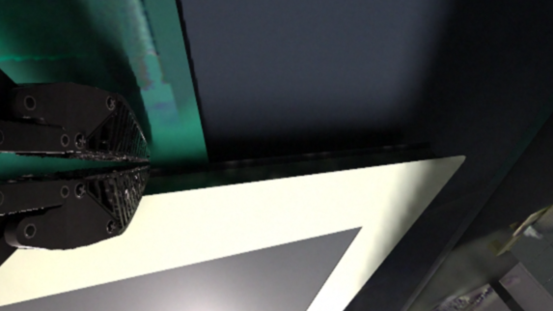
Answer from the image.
distance from camera to the point at [227, 306] (inches):
13.1
the point at [63, 92] ↔ the point at [227, 306] distance (inches):
10.6
est. distance the point at [25, 18] to the point at [544, 143] (inches):
24.0
the point at [454, 99] vs the point at [63, 92] nearer:
point at [63, 92]
d(the point at [327, 283], the point at [454, 99]) (inches):
9.0
